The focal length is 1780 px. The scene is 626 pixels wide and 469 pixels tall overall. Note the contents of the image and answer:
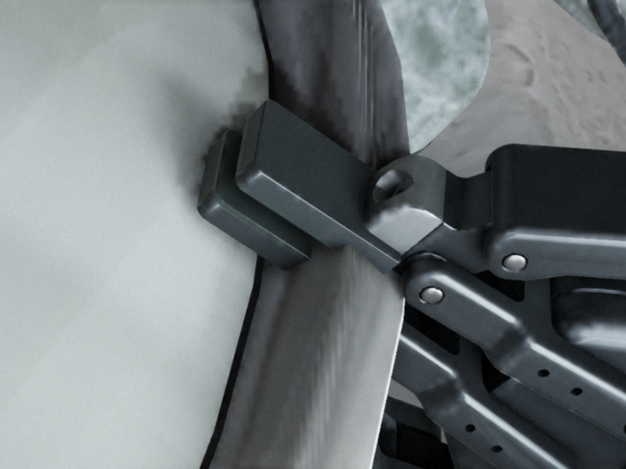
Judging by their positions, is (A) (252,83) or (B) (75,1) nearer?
(B) (75,1)

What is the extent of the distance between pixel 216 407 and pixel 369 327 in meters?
0.034

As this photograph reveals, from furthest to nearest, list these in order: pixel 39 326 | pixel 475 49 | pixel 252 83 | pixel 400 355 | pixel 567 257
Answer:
1. pixel 475 49
2. pixel 252 83
3. pixel 400 355
4. pixel 567 257
5. pixel 39 326

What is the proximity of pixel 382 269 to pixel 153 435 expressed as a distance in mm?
58

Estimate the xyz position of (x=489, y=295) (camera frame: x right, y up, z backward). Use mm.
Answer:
(35, -12, -357)

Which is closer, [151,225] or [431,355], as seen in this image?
[151,225]

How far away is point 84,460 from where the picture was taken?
32.4 centimetres

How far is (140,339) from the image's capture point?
0.337 metres

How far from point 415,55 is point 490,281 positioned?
1.371 feet

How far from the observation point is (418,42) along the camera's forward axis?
30.96 inches

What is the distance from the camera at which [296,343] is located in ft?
1.133

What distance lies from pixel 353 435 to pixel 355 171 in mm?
57

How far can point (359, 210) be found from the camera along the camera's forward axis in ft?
1.167

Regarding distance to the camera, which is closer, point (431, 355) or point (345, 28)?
point (431, 355)

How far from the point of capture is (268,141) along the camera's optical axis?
348 millimetres

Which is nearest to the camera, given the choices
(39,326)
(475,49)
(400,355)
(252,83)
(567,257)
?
(39,326)

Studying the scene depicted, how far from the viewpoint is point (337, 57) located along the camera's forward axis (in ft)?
1.289

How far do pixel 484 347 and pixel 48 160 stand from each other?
98 mm

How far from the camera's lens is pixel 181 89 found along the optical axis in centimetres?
37.2

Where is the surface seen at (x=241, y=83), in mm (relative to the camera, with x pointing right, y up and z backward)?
(-16, 33, -391)

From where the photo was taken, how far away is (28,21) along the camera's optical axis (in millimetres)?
348

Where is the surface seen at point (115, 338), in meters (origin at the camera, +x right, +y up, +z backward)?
(-0.037, -0.019, -0.333)

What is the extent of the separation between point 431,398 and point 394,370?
0.034ft
